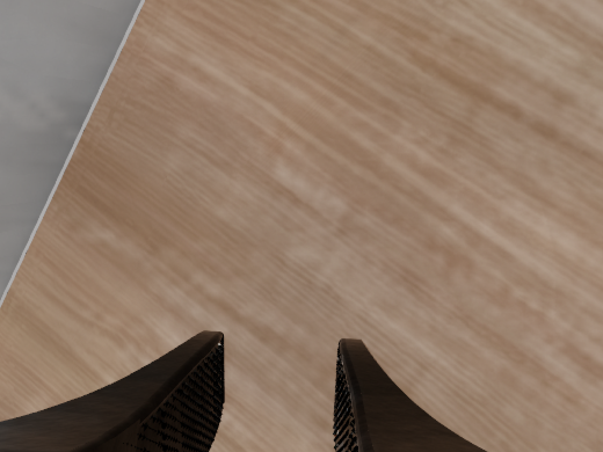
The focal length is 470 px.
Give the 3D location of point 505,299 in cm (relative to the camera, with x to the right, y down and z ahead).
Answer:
(9.1, 3.3, 20.8)

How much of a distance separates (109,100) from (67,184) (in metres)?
0.058

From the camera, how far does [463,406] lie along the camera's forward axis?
0.216m

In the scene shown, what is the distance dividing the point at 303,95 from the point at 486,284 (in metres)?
0.125

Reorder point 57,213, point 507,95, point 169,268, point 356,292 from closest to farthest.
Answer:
point 507,95 < point 356,292 < point 169,268 < point 57,213

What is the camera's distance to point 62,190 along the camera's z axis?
291 millimetres

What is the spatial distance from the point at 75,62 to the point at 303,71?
12.2 cm

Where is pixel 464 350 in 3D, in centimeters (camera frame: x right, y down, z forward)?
(7.5, 5.8, 21.5)

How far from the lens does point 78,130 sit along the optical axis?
284 millimetres

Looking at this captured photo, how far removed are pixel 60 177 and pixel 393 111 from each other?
0.203m

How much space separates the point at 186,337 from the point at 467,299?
15.4 cm

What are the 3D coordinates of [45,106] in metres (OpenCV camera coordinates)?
(-0.135, -0.064, 0.256)

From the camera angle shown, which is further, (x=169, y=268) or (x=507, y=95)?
(x=169, y=268)

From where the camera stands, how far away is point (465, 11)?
207 mm

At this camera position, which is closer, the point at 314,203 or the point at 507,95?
the point at 507,95

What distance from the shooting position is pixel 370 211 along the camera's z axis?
0.743 ft

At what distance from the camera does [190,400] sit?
94 mm

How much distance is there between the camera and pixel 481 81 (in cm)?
20.7

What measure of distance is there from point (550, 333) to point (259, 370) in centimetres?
14.4

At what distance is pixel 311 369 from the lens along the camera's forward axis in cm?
24.1

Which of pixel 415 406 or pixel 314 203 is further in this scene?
pixel 314 203

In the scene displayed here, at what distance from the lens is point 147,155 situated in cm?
26.8

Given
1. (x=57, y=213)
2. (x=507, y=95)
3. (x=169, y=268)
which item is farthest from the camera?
(x=57, y=213)
